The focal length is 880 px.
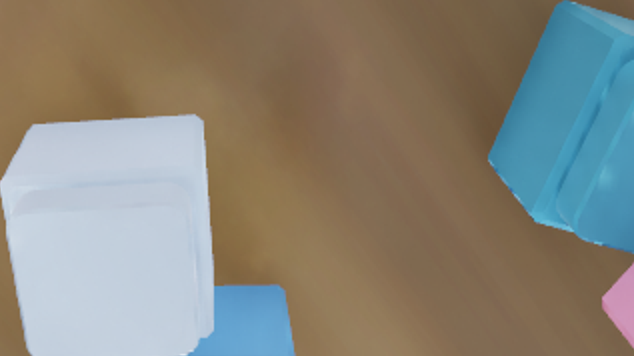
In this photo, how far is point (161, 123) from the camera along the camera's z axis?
96 mm

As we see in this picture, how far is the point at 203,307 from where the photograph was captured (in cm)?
9.0

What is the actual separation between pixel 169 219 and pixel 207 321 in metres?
0.016

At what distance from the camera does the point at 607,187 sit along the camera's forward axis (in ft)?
0.277

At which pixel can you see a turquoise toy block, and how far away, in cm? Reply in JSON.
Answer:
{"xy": [575, 125], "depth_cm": 8.7}

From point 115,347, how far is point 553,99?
0.168 ft

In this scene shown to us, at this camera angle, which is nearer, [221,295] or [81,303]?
[81,303]

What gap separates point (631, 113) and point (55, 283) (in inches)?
2.17

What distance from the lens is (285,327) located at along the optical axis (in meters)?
0.100

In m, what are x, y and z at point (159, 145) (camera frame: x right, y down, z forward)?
(-0.016, -0.003, 0.090)

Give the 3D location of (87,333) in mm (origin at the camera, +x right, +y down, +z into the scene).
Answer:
(-23, 15, 84)

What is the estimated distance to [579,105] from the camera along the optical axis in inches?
3.45

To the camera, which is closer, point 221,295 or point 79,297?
point 79,297

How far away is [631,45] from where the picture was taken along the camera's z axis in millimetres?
84

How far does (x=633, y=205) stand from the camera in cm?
8.5

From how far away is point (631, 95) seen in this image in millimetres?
82

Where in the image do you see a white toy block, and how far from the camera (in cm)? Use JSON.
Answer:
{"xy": [113, 181], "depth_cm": 8.3}
